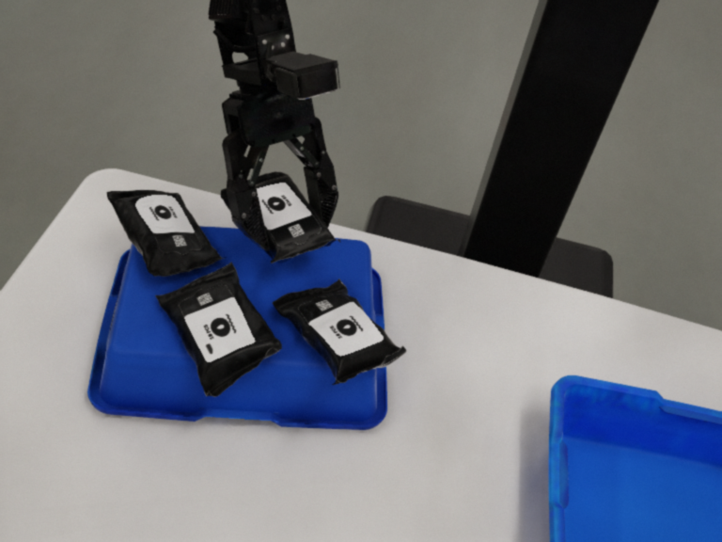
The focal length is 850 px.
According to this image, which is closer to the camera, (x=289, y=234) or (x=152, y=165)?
(x=289, y=234)

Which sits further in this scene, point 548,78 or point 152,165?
point 152,165

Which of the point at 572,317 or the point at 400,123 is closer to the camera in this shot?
the point at 572,317

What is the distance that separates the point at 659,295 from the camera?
2218 millimetres

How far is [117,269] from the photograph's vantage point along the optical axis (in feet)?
3.31

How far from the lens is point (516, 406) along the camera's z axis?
968 millimetres

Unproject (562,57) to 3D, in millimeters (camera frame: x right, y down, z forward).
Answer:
(302, -319, 1267)

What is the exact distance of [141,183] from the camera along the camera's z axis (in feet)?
3.70

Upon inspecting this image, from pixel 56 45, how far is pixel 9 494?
2071 millimetres

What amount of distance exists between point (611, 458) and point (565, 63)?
2.034 feet

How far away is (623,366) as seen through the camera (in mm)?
1029

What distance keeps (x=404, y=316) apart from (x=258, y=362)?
25.4 centimetres

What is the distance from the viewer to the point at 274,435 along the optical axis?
0.90m

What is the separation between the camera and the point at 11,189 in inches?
84.70

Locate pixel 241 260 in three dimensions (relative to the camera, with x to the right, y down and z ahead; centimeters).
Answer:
(-13.5, -1.2, 95.1)

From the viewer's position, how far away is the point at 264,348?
0.84 meters

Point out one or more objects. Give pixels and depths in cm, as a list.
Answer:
- black packet (282, 215): 91.3 cm

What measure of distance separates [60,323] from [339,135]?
63.49 inches
